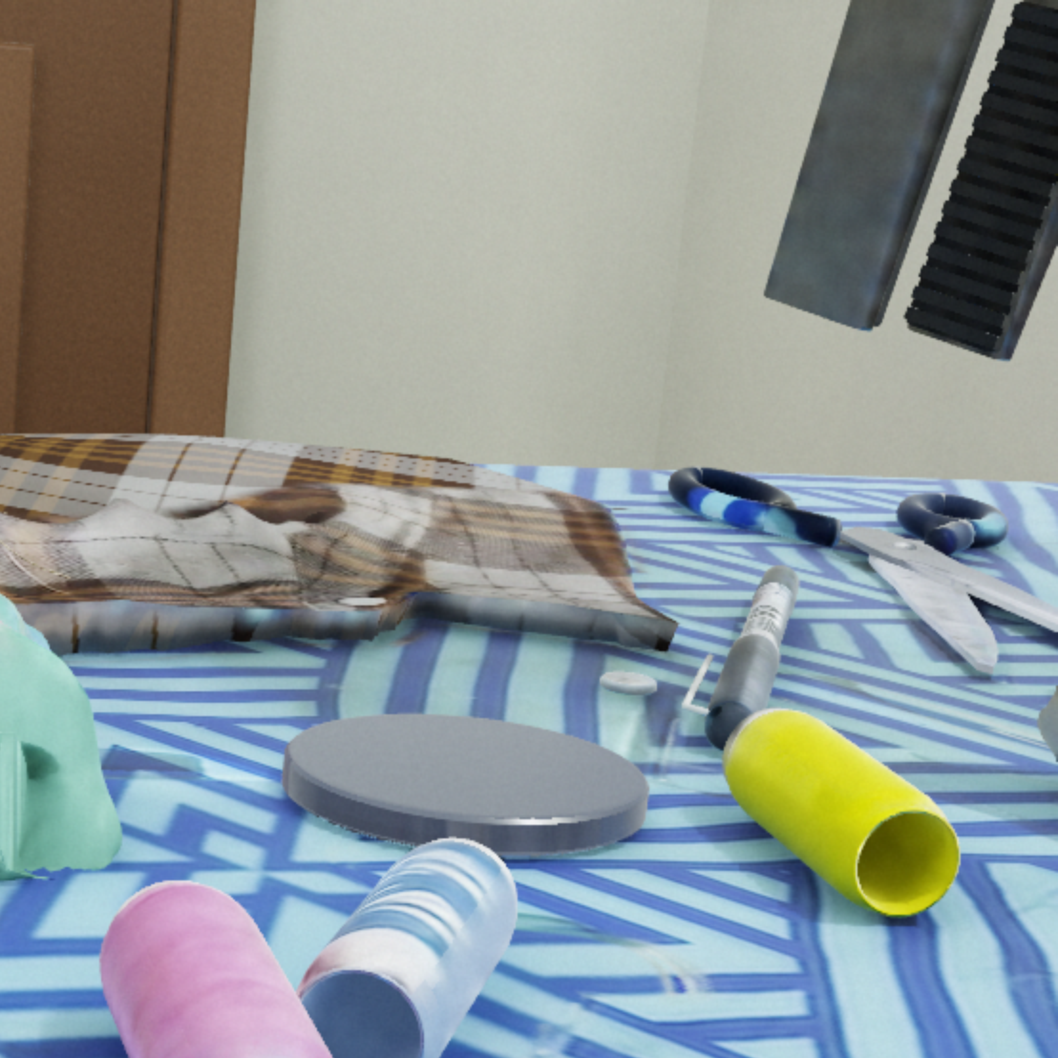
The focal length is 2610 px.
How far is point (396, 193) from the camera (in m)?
2.383
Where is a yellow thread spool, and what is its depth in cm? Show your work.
Location: (896, 864)
Endpoints: (799, 859), (880, 764)
Apparent size = √((880 - 799)² + (859 - 764)²) = 125 px
Real size ≈ 2.0 cm
Depth = focal length × real size / apparent size = 2610 × 2.0 / 125 = 41.8 cm
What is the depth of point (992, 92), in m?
0.493
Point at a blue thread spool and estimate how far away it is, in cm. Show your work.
Location: (363, 995)
Endpoints: (350, 916), (465, 1012)
Apparent size = √((465 - 350)² + (1012 - 916)²) = 150 px
Real size ≈ 1.9 cm
Depth = focal length × real size / apparent size = 2610 × 1.9 / 150 = 33.1 cm
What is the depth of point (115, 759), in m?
0.468
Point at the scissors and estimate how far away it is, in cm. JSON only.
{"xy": [927, 591], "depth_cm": 65.4}
